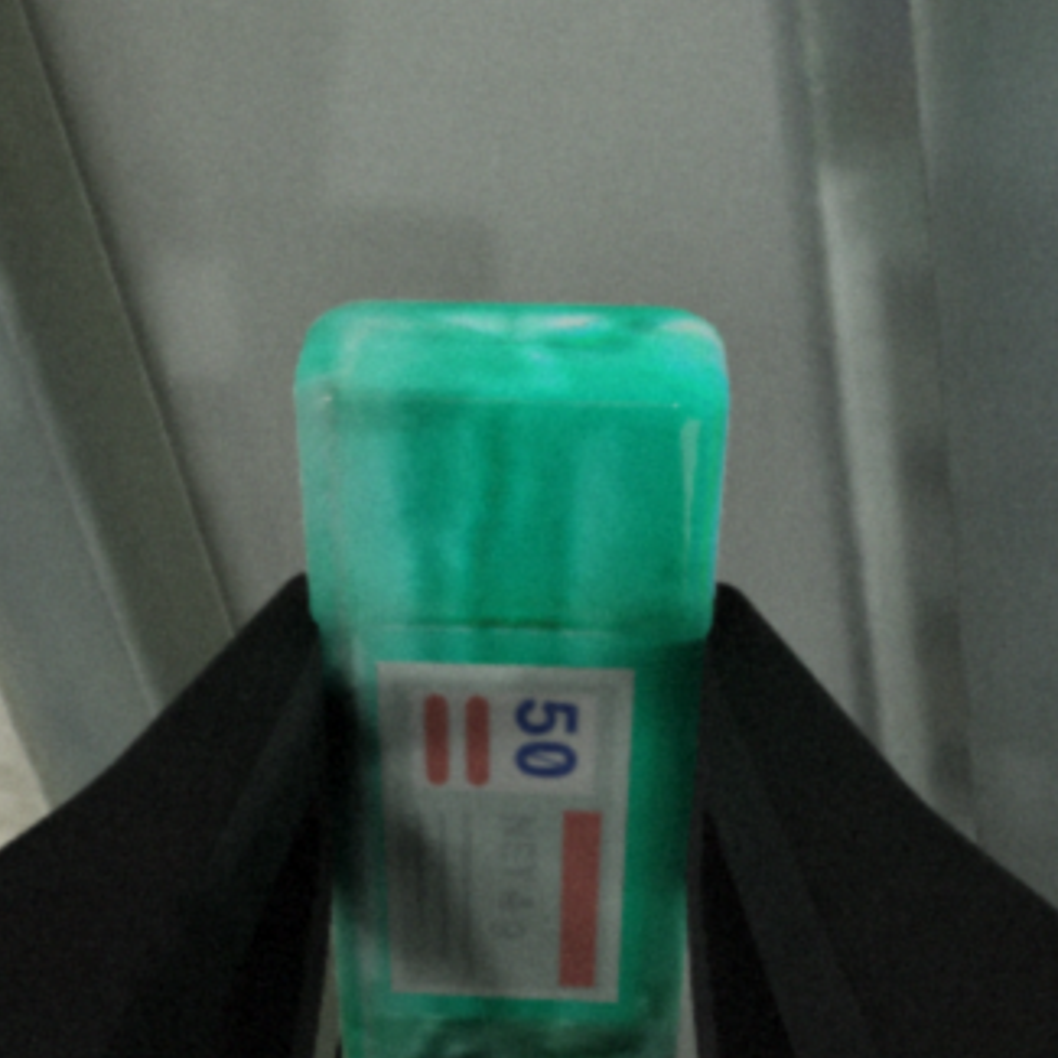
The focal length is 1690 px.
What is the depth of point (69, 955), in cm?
6.6
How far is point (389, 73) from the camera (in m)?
0.162
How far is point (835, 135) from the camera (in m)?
0.153
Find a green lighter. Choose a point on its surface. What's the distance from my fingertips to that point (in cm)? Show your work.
Where the fingertips would meet: pixel (512, 647), depth: about 11.8 cm
Green lighter: pixel (525, 948), depth: about 11.6 cm
Forward = object depth - fingertip depth = 11.6 - 11.8 = -0.2 cm
Right of the fingertips: about 0.1 cm
Down from the fingertips: about 2.0 cm
Straight-line distance = sqrt(forward^2 + right^2 + down^2) = sqrt((-0.2)^2 + 0.1^2 + 2.0^2) = 2.0 cm
